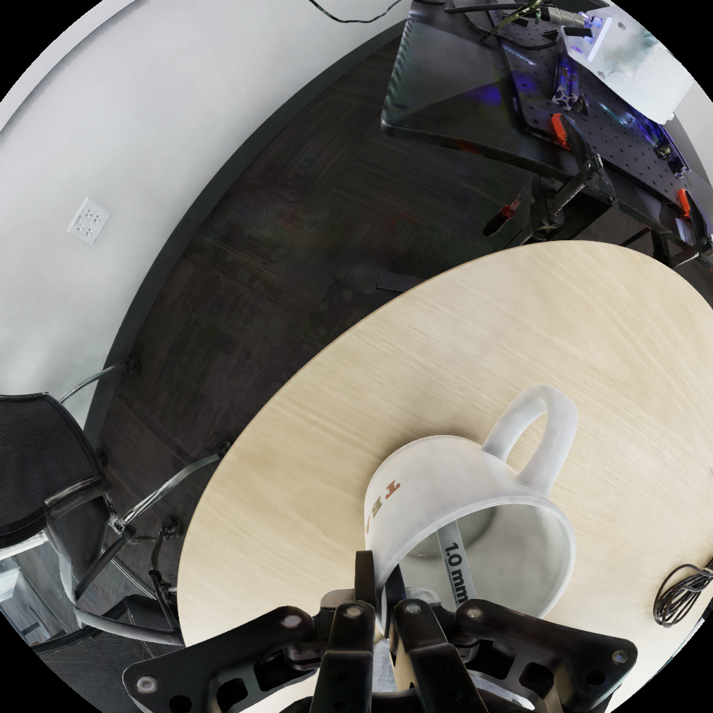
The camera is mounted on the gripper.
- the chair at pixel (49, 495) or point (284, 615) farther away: the chair at pixel (49, 495)
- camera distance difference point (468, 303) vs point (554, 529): 107 mm
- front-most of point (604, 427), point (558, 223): point (604, 427)
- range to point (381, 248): 997 mm
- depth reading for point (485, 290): 206 mm
